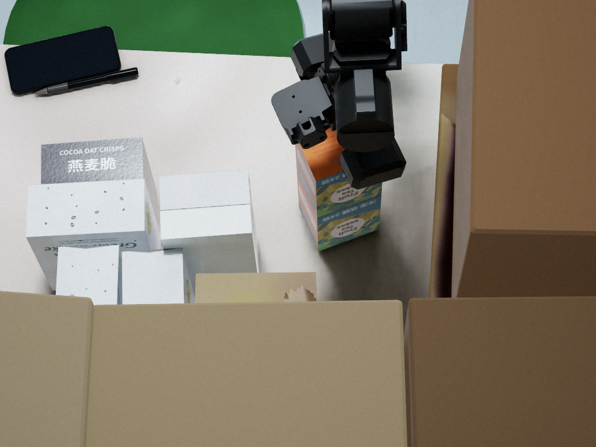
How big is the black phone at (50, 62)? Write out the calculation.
True size ~ 15.0 cm
Edge pixels: (7, 72), (117, 47)
Size in the image = sqrt((117 - 7)**2 + (72 - 47)**2) = 113 px
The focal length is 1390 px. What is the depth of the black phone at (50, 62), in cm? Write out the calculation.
Distance from the camera = focal length * true size / size in the image = 1390 * 15.0 / 113 = 184.5 cm
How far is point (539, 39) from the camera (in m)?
1.30
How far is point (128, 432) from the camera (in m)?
1.22
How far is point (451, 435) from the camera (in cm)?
119.5
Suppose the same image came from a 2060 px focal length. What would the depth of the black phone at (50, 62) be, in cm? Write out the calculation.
Distance from the camera = focal length * true size / size in the image = 2060 * 15.0 / 113 = 273.5 cm
